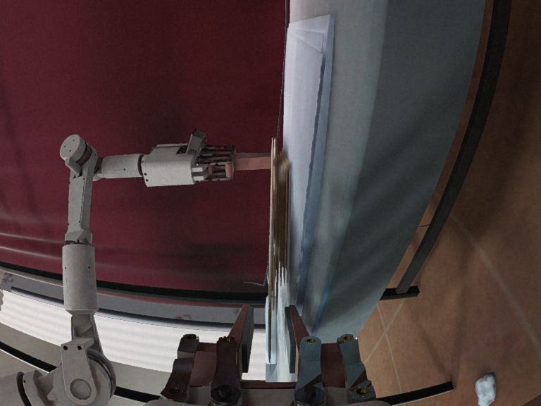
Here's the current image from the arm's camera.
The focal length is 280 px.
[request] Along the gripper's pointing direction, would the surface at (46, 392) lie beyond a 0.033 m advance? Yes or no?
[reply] no
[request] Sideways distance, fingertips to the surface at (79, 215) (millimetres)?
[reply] 292 mm to the left
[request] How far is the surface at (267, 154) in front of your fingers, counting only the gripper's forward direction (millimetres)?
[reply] 243 mm
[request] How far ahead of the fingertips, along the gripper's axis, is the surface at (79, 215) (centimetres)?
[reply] 16.6 cm
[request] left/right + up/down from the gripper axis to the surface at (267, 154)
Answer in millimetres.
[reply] 4 mm to the left; 166 mm up
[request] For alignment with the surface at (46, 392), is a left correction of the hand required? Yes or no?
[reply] yes
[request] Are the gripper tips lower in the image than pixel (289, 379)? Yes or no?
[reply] no
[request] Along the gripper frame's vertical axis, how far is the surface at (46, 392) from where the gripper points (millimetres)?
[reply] 147 mm down
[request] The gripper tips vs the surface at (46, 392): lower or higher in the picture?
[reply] higher
